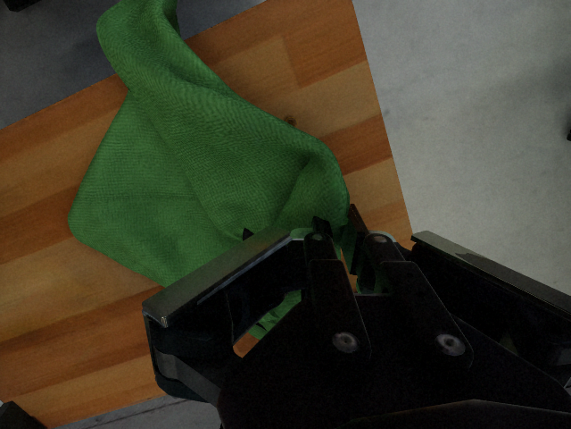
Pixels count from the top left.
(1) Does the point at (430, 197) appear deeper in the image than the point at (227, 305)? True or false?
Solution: true
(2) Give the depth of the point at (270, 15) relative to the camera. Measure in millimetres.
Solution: Estimated at 168 millimetres.
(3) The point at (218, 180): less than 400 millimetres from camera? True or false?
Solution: true
